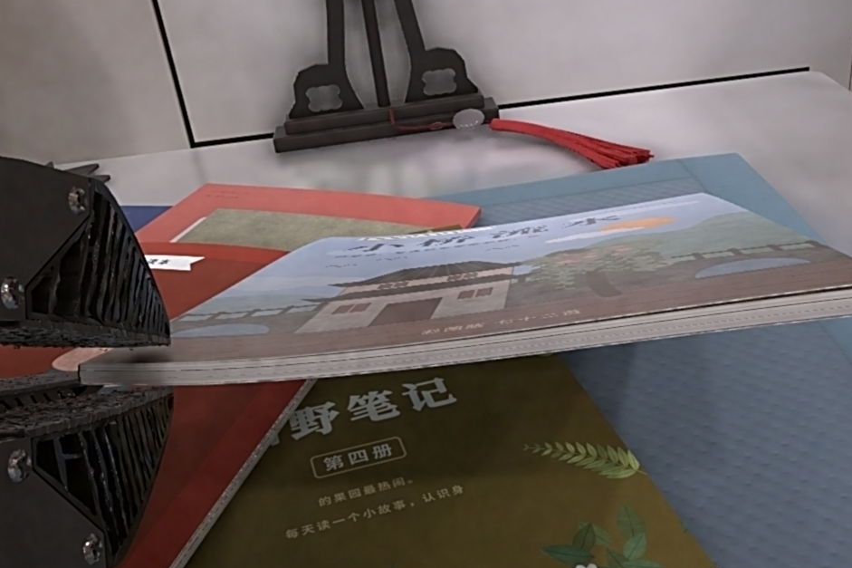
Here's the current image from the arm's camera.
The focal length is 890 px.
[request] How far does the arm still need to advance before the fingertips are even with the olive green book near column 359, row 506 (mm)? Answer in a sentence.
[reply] Along the tool axis, the olive green book near column 359, row 506 sits beyond the tool tip by 69 mm.
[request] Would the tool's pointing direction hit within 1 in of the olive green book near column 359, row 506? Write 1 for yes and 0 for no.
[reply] 0
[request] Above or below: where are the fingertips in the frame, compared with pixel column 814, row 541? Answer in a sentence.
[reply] In the frame, the fingertips are above pixel column 814, row 541.
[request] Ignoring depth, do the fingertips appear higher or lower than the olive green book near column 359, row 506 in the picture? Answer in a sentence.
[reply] In the picture, the fingertips appear higher than the olive green book near column 359, row 506.
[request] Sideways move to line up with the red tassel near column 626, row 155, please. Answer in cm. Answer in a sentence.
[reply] Lining my fingers up with the red tassel near column 626, row 155 takes a sideways move of 13.0 cm right.
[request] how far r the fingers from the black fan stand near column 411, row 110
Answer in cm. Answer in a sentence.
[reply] The straight-line distance between the gripper tips and the black fan stand near column 411, row 110 is 43.5 cm.
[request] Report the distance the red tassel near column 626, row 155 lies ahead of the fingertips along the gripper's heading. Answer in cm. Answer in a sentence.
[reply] Along where the gripper points, the separation between its tips and the red tassel near column 626, row 155 is 32.5 cm.
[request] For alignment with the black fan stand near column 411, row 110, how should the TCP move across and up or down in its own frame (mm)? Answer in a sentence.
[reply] To line the gripper up with the black fan stand near column 411, row 110 in its own frame, it should move 8 mm left and 160 mm up.
